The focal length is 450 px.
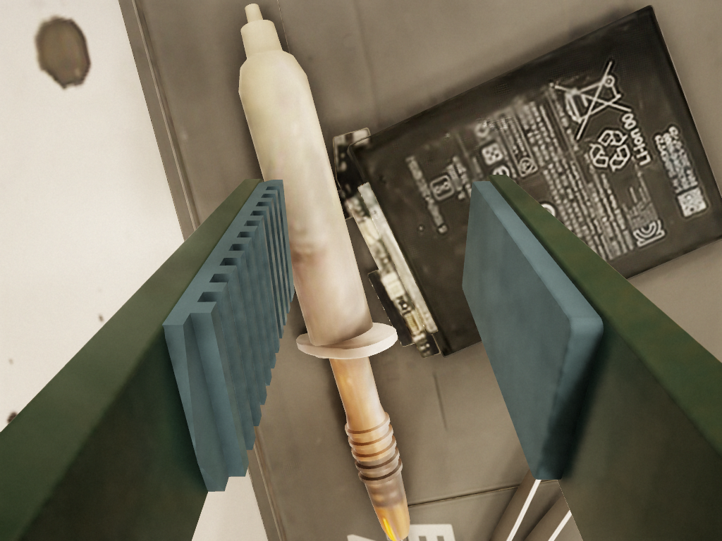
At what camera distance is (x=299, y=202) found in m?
0.11

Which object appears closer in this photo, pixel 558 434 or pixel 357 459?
pixel 558 434

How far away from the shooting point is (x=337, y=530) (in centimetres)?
14.2

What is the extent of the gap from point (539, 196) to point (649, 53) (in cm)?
4.3

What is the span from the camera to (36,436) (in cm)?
3.1

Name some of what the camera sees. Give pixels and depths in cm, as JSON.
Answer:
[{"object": "silver tweezers", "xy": [519, 502], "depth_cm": 13.3}, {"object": "pale syringe", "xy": [302, 166], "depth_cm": 10.9}]

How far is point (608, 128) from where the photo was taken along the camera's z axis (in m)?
0.12

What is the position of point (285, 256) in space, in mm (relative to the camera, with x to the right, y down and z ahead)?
(-14, -3, 86)

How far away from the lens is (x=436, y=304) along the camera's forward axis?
0.12 meters

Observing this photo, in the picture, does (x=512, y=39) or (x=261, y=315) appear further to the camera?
(x=512, y=39)

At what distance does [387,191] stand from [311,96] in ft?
0.10

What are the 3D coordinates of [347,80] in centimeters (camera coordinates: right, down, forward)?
(-0.4, -5.2, 12.3)

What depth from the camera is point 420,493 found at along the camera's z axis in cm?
14.0

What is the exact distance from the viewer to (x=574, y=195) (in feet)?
0.39

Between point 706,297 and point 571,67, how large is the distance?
0.247 ft

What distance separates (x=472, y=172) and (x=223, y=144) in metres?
0.07

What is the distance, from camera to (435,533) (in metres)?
0.14
